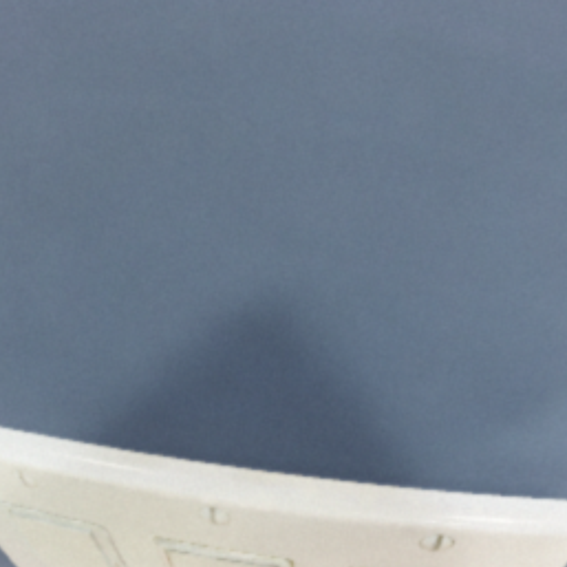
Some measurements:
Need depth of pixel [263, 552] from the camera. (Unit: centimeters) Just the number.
10.9
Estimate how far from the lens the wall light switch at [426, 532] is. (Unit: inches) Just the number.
3.7
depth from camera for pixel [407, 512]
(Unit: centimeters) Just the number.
9.4
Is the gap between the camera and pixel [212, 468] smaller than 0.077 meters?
No.
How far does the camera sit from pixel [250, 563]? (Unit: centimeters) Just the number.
11.1
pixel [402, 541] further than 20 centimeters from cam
No.
